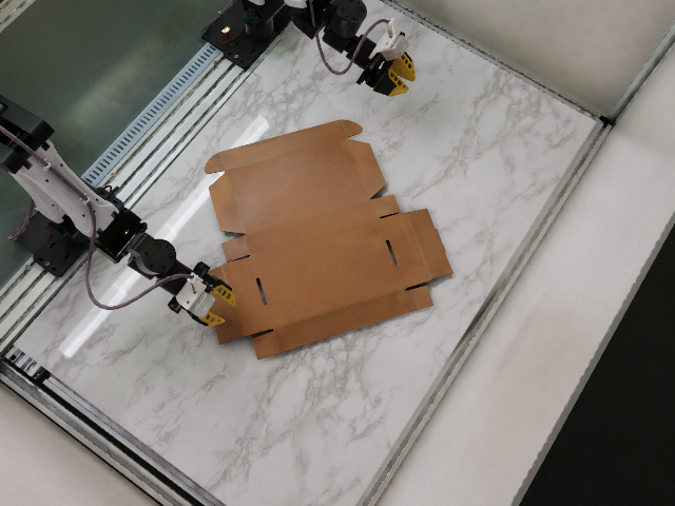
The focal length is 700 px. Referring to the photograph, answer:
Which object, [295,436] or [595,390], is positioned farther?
[595,390]

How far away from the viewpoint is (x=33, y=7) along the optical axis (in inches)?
63.94

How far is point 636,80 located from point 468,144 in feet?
1.188

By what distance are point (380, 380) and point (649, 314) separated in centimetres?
128.2

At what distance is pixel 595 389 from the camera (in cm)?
214.0

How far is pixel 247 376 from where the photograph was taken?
1.330 m

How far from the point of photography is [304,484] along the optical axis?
126.3cm

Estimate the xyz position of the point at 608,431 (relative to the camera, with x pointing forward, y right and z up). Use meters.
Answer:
(2.095, 0.812, -0.536)

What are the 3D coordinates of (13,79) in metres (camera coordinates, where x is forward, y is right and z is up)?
(1.552, -0.721, 0.386)

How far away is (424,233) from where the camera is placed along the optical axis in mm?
1436

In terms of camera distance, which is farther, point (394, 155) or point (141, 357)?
point (394, 155)

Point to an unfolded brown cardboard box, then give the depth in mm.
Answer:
(292,221), 1431 mm

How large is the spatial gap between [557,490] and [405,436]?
934 mm

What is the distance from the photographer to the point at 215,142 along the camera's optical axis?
1511 mm

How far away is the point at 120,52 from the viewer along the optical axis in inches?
62.50

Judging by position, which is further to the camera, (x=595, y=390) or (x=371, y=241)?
(x=595, y=390)

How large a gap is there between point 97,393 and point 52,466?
397mm

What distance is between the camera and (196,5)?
1641 millimetres
